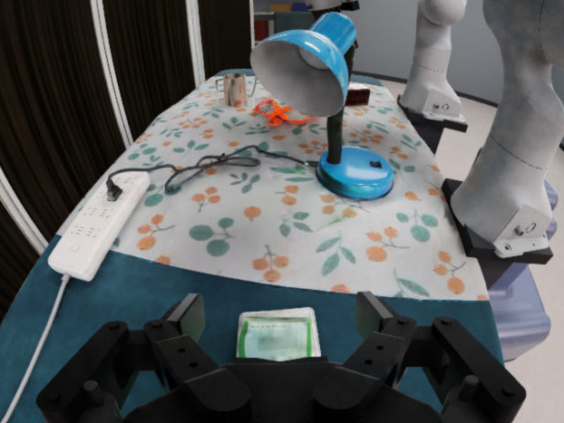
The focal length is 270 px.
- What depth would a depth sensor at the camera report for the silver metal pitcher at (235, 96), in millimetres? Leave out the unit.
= 705
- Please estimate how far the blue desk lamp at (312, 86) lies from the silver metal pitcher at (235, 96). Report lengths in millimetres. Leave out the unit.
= 449
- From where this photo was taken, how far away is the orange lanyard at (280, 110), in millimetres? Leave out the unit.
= 671
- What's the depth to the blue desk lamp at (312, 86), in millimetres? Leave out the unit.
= 324
